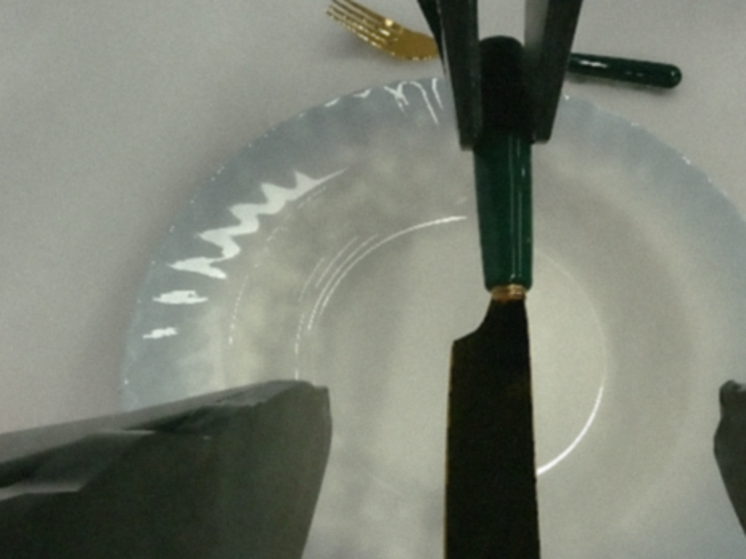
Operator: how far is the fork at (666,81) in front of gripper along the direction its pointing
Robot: 0.227 m
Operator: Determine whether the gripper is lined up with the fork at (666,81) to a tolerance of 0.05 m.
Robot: No
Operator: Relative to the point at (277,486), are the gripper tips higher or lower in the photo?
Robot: Higher
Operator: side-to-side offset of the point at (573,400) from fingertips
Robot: Right by 0.033 m
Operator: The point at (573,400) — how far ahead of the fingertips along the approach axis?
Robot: 0.075 m
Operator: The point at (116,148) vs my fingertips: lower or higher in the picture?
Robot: Higher
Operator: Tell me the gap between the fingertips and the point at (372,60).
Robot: 0.258 m
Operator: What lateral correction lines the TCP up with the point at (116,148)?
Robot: Left by 0.169 m
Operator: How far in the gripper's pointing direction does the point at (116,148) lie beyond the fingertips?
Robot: 0.190 m
